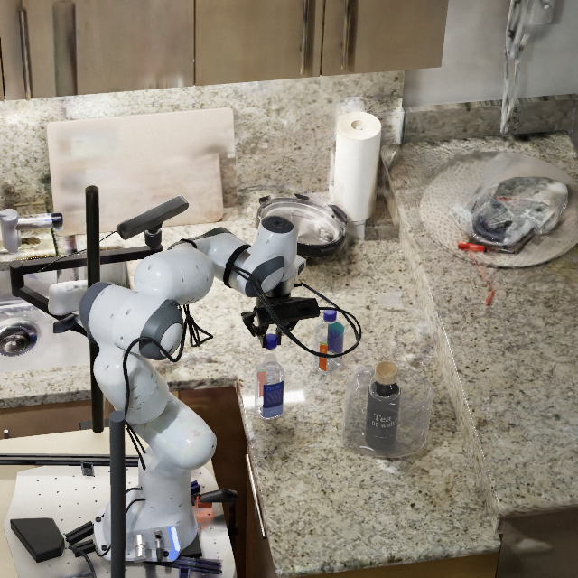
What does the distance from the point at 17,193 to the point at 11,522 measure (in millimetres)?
1006

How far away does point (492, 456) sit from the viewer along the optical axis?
4149mm

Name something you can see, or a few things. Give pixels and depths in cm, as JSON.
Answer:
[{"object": "paper towel roll", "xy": [353, 144], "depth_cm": 466.7}, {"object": "clear plastic package", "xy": [533, 200], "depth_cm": 470.1}, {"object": "power brick", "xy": [44, 536], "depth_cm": 411.7}]

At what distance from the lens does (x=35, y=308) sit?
15.909 feet

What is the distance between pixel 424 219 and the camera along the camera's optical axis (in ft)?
15.395

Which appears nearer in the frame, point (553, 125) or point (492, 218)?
point (492, 218)

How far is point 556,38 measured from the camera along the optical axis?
15.683 ft

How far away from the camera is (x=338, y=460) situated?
428.5 cm

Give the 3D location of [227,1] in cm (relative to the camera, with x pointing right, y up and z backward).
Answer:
(-13.3, 62.0, -413.7)

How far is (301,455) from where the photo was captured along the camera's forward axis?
4.292 meters

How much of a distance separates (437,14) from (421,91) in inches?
22.98

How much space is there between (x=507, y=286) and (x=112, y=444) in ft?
4.672

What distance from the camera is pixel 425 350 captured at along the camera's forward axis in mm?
4539

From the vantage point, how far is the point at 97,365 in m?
3.685

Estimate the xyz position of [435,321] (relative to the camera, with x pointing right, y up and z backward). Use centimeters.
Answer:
(34.2, -7.5, -447.0)

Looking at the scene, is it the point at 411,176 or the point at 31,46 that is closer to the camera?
the point at 31,46

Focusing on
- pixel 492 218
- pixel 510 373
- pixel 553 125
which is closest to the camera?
pixel 510 373

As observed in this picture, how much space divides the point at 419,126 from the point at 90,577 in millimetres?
1502
